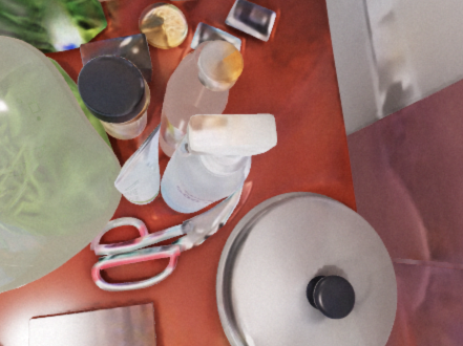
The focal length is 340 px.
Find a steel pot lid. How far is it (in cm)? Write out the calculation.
Position in the image: (294, 305)
Edges: (216, 291), (396, 291)
Apparent size = 396 − 216 = 180 px
Real size ≈ 23.5 cm
Distance from the camera = focal length × real size ÷ apparent size = 340 × 23.5 ÷ 180 = 44.4 cm
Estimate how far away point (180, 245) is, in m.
0.422
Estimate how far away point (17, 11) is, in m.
0.409
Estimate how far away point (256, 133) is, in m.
0.215
